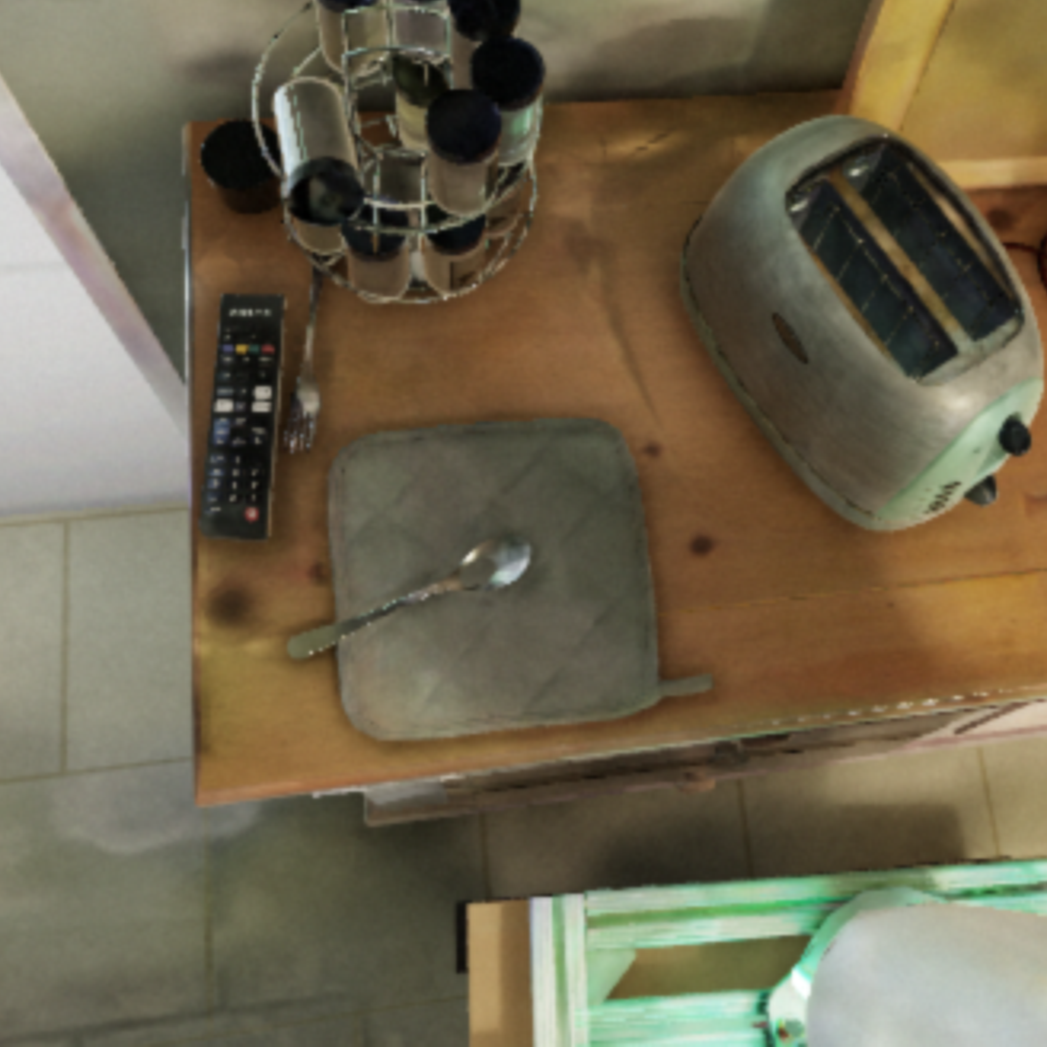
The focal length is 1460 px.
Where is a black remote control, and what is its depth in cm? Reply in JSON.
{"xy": [247, 365], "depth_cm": 99.7}
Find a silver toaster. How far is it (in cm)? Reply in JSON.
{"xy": [805, 317], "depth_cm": 91.4}
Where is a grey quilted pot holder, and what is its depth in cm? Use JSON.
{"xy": [394, 518], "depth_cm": 99.0}
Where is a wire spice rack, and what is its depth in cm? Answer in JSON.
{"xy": [387, 170], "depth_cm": 108.7}
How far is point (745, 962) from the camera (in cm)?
105.7
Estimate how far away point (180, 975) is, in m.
1.667
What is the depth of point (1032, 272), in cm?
114.2
